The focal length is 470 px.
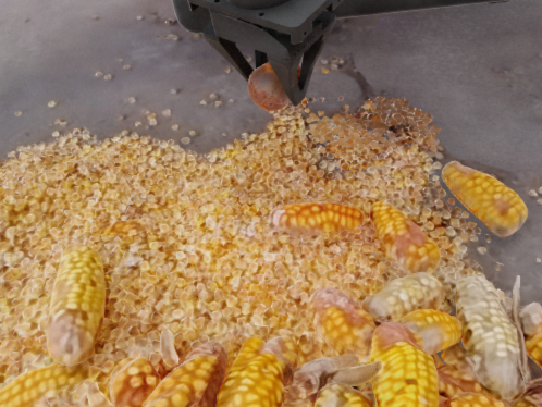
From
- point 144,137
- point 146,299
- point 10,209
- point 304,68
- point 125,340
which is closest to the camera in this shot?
point 125,340

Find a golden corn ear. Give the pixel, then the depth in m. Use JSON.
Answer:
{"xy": [251, 380], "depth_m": 0.271}

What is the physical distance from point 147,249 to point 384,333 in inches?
8.10

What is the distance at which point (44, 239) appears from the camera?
1.330 feet

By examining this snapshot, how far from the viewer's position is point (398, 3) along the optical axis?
1.717 ft

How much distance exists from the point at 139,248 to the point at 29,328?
3.68 inches

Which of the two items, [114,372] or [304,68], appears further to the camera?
[304,68]

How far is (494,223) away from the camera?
378mm

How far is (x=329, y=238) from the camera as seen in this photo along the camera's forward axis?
0.400 m

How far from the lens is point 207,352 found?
29.3 centimetres

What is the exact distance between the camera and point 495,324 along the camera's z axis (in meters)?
0.309

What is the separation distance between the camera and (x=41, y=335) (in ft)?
1.137

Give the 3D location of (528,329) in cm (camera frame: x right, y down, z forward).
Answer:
(18.0, 8.8, 32.3)

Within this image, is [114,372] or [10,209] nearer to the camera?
[114,372]

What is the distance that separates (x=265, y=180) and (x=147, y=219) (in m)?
0.115

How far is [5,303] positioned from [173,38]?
0.401 meters

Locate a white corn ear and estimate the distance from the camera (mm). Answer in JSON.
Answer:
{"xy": [488, 324], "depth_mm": 311}

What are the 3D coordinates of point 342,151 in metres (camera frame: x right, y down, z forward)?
(0.072, -0.052, 0.467)

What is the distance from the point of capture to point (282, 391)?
0.914 feet
